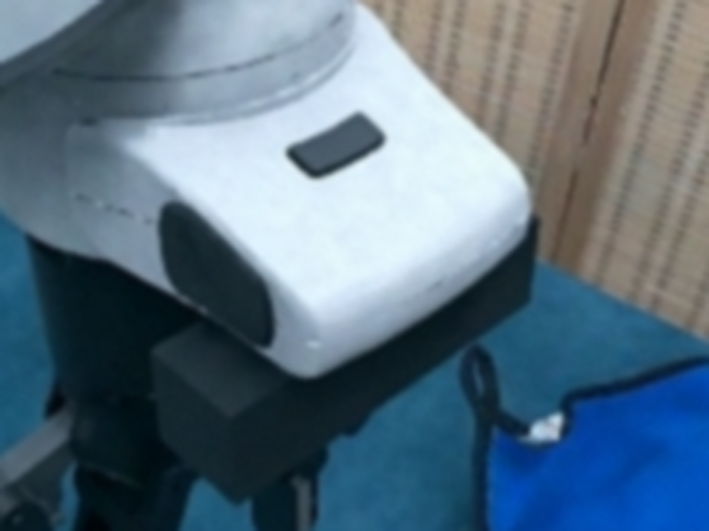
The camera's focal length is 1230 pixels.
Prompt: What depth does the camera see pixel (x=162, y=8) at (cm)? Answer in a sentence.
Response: Pixel (x=162, y=8) appears at a camera distance of 22.6 cm.

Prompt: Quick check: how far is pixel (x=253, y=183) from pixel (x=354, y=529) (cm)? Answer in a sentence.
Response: The estimated distance from pixel (x=354, y=529) to pixel (x=253, y=183) is 47.5 cm.

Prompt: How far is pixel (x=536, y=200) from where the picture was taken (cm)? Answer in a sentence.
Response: Measured from the camera, pixel (x=536, y=200) is 124.5 cm away.

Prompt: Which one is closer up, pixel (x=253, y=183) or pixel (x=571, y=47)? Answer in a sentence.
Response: Of pixel (x=253, y=183) and pixel (x=571, y=47), the one in front from the camera's view is pixel (x=253, y=183).

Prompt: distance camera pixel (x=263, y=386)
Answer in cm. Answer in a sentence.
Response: From the viewpoint of this photo, pixel (x=263, y=386) is 23.7 cm away.

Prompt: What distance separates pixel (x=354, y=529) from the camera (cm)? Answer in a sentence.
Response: By my estimate, pixel (x=354, y=529) is 68.2 cm from the camera.

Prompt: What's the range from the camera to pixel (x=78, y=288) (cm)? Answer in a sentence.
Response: Measured from the camera, pixel (x=78, y=288) is 28.2 cm away.

